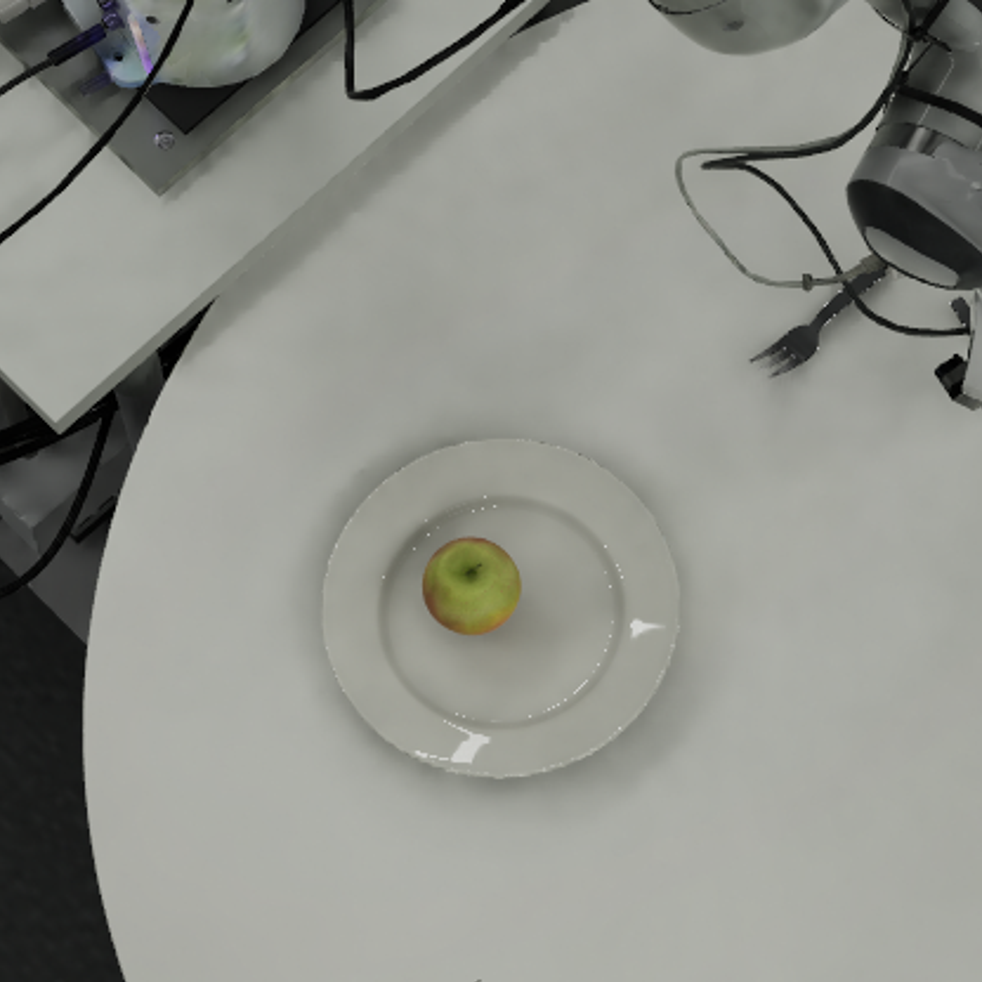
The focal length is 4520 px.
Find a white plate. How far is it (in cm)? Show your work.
Position in the image: (529, 702)
Opposite edges: (321, 609), (679, 609)
Size in the image = 679 − 321 = 358 px
Physical size ≈ 25.3 cm
Depth = focal length × physical size ÷ size in the image = 4520 × 25.3 ÷ 358 = 319.4 cm
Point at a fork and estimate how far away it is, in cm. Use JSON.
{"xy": [799, 336], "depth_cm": 329.0}
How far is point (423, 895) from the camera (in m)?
3.152
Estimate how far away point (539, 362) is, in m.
3.291
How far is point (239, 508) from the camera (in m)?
3.257
